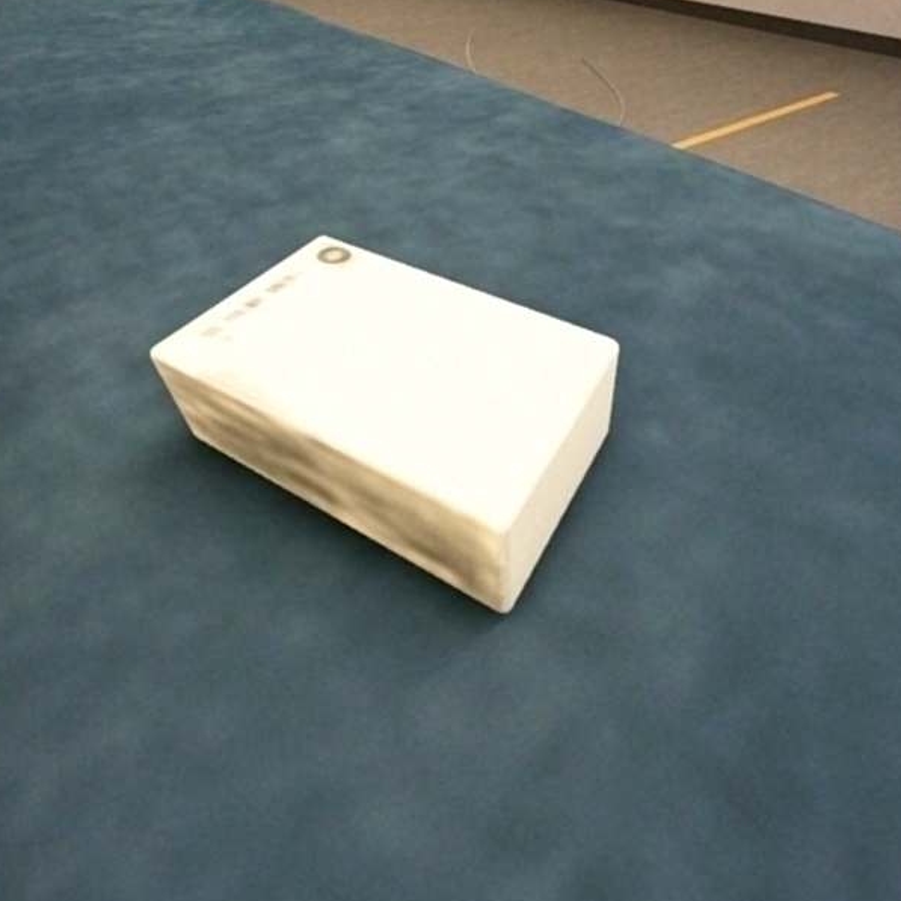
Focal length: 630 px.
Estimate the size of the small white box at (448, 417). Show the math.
Actual size ~ 7.5 cm
Edges: (229, 297), (576, 487)
Apparent size = sqrt((576 - 229)**2 + (487 - 297)**2) = 396 px
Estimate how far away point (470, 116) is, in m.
0.280
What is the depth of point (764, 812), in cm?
8.1
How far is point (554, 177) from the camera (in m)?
0.231
